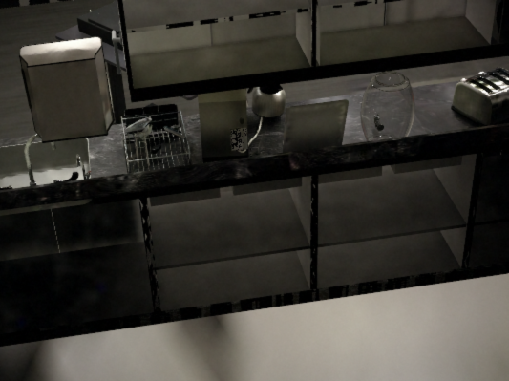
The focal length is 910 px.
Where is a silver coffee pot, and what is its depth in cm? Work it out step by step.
Position in the image: (271, 106)
Edge pixels: (252, 101), (285, 101)
Size in pixels = 285 − 252 = 33 px
Actual size ≈ 16.1 cm
Distance = focal length × actual size / size in pixels = 910 × 16.1 / 33 = 444.0 cm
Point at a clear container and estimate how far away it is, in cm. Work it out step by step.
Position in the image: (384, 118)
Edge pixels: (361, 108), (414, 101)
Size in pixels = √((414 − 361)² + (108 − 101)²) = 53 px
Actual size ≈ 23.7 cm
Distance = focal length × actual size / size in pixels = 910 × 23.7 / 53 = 406.9 cm
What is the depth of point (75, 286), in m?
4.742
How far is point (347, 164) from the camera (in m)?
4.184
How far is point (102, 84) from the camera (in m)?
3.840
